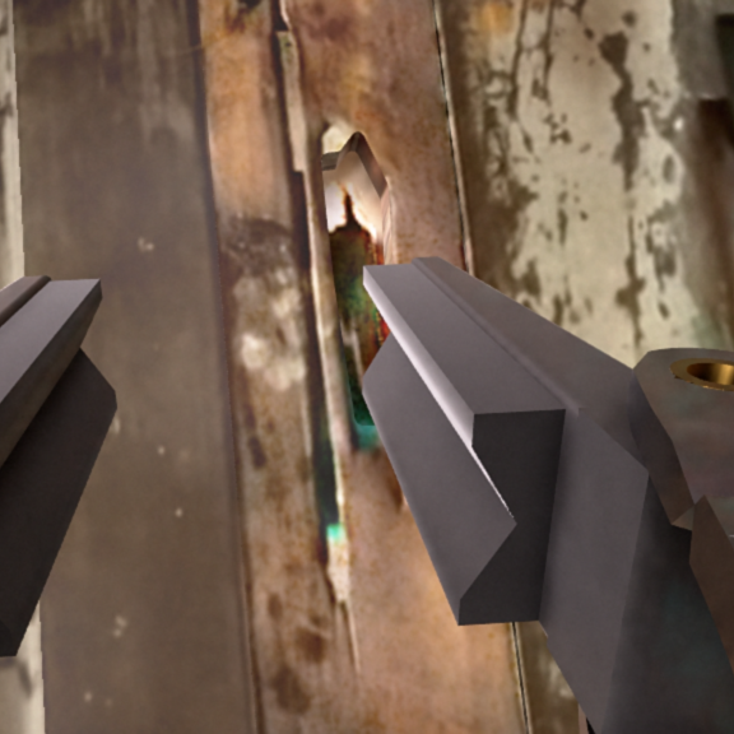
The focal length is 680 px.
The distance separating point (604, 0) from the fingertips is 19.4 centimetres.
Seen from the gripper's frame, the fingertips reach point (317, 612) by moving 2.1 centimetres right, 10.1 centimetres down and 5.2 centimetres forward.
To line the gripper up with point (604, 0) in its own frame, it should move 11.8 centimetres right and 6.5 centimetres up.
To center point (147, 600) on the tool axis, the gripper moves 2.8 centimetres left and 9.7 centimetres down.
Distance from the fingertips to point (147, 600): 11.5 centimetres.
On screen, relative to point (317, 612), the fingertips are higher.
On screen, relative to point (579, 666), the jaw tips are higher.
